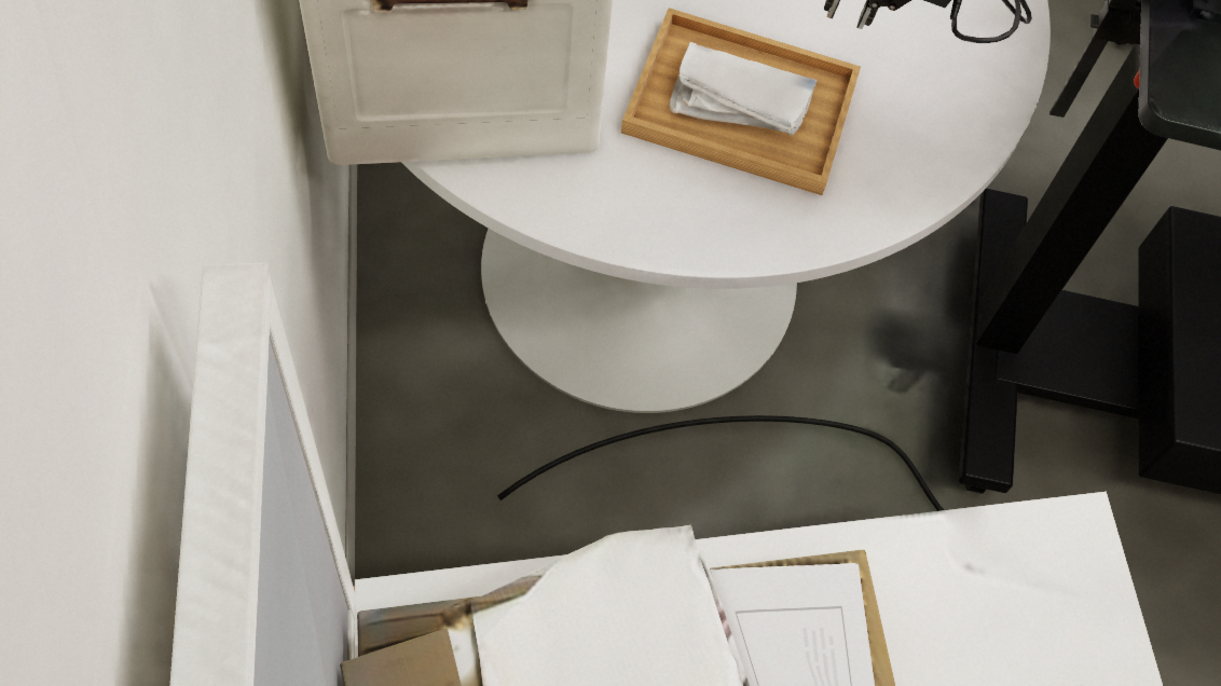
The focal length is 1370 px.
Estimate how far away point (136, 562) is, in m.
0.723
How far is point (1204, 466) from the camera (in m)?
2.073
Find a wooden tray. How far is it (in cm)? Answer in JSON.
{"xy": [785, 176], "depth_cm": 153.7}
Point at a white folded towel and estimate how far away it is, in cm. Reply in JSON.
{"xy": [717, 83], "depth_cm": 154.8}
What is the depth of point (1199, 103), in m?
1.349
